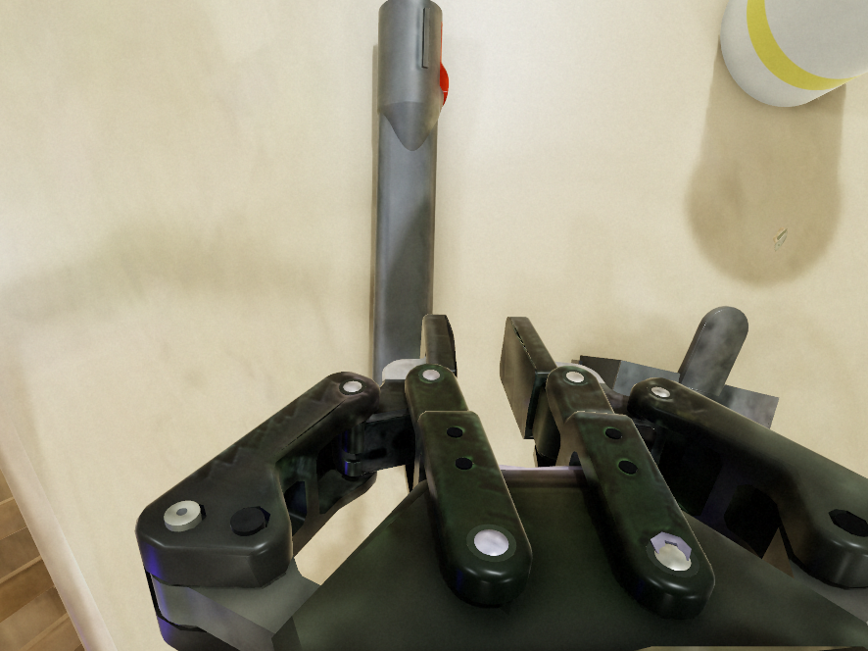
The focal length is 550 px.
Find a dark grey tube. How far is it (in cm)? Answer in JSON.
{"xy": [404, 63], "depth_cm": 27.7}
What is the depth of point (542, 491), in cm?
9.7
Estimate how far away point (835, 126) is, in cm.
33.1
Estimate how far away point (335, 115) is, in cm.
31.0
